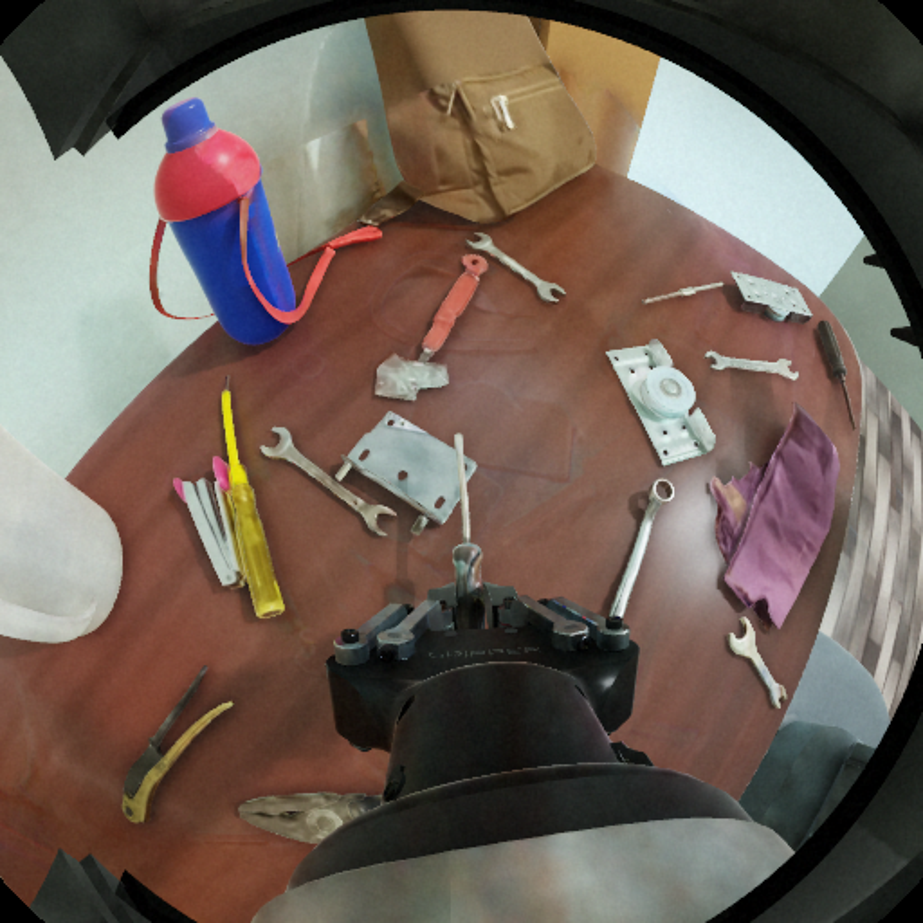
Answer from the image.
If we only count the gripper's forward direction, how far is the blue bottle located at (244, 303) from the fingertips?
That'd be 7.1 cm.

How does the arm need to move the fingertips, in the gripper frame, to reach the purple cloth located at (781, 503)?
That's 26.0 cm right, 3.4 cm up and 4.5 cm forward.

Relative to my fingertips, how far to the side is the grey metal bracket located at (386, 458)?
5.4 cm left or so.

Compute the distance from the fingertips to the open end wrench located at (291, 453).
I estimate 16.5 cm.

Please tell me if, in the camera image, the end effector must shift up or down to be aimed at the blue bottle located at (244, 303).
Up, toward the blue bottle located at (244, 303).

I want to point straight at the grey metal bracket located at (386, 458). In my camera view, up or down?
Move the hand up.

